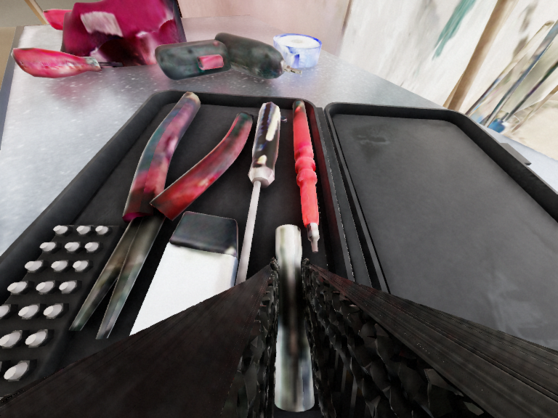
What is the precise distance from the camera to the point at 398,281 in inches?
3.72

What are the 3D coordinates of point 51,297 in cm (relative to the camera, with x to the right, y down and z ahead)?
(-10.4, 4.1, 7.5)

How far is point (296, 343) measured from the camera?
6.6 cm

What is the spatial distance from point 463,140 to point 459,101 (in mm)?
369

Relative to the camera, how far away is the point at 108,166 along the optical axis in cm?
12.5

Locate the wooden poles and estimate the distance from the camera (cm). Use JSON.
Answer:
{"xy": [497, 17], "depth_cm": 32.0}

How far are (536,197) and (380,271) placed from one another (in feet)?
0.575

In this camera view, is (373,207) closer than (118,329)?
No

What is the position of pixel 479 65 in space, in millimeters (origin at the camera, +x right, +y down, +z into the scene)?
(435, -312, 358)

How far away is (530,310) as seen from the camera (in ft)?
0.299

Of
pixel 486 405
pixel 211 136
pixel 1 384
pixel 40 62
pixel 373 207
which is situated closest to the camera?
pixel 486 405

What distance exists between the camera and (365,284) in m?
0.087

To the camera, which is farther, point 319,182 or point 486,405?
point 319,182

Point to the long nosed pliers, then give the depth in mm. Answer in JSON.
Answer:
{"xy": [135, 242], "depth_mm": 87}

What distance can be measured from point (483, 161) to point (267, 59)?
0.286 meters

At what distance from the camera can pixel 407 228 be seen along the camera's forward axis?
114 millimetres

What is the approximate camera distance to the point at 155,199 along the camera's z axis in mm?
97

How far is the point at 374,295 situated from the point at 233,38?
0.361 metres

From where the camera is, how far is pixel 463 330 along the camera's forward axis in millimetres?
23
